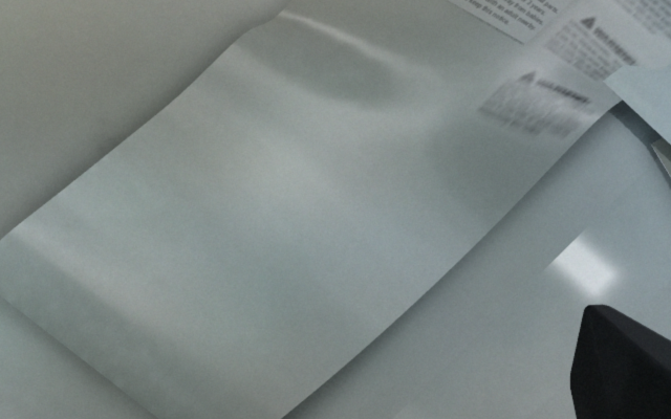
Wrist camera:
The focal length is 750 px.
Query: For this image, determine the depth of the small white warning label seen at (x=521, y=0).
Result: Around 8.0 inches
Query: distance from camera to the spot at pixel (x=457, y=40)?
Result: Around 8.2 inches
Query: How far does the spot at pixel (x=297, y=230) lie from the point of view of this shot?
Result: Around 8.2 inches
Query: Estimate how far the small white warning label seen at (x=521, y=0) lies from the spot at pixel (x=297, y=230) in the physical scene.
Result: Around 3.4 inches
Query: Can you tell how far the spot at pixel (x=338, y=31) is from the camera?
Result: Around 8.3 inches
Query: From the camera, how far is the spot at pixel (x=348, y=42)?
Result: Around 8.3 inches
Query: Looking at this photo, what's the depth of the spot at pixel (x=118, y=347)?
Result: Around 7.7 inches
